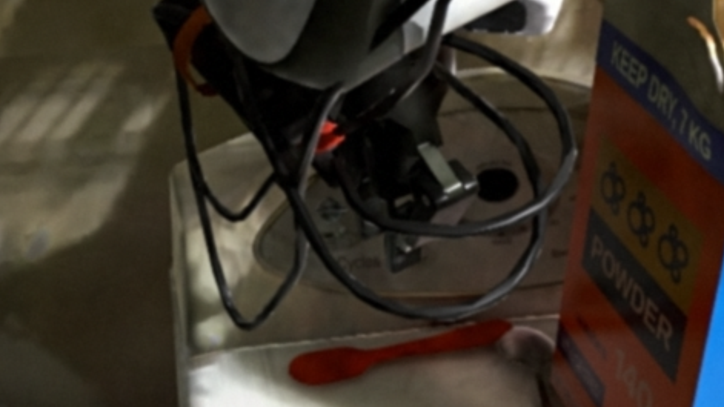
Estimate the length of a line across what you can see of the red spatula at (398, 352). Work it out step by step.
True size ≈ 15.8 cm
Edge pixels: (289, 372), (505, 334)
Apparent size = √((505 - 289)² + (372 - 334)²) = 219 px
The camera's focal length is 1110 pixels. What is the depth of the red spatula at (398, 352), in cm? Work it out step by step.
Distance from the camera = focal length × true size / apparent size = 1110 × 15.8 / 219 = 80.1 cm
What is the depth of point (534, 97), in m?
0.831
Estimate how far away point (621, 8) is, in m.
0.619
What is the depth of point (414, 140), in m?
0.557
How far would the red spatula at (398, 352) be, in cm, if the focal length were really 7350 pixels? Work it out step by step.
Distance from the camera = focal length × true size / apparent size = 7350 × 15.8 / 219 = 530.3 cm
